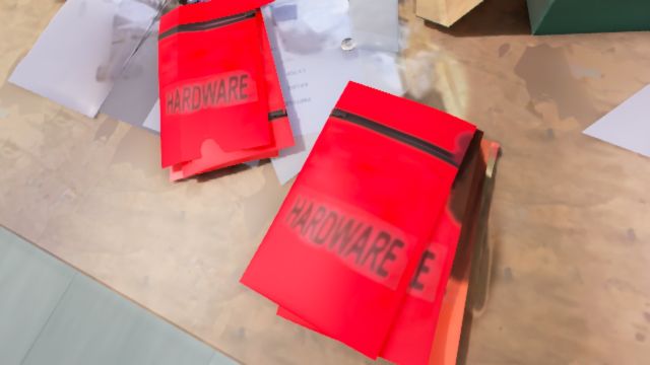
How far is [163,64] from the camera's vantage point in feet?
1.257

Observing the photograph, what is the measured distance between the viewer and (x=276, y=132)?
0.346 metres

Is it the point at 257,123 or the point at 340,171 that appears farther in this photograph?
the point at 257,123

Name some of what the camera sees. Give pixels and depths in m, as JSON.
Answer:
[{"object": "red pouches", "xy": [383, 184], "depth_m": 0.272}, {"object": "red hardware pouch", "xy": [221, 60], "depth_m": 0.371}]

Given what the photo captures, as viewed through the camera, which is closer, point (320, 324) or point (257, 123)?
point (320, 324)

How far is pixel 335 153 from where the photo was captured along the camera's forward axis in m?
0.286

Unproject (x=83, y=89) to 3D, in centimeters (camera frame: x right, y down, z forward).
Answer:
(-28.8, -11.1, 41.1)

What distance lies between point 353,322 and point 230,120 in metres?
0.226

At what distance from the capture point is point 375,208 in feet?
0.870

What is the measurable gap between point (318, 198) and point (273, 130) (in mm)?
105

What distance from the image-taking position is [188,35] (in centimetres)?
38.5

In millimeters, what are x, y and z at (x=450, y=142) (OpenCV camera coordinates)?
(103, -33, 282)

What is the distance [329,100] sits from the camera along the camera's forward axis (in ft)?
1.202

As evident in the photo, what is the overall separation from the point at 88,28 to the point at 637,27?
61.4cm

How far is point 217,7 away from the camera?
1.307ft

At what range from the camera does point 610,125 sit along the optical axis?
1.040 ft

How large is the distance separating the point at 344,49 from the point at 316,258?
240 millimetres

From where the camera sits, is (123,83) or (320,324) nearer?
(320,324)
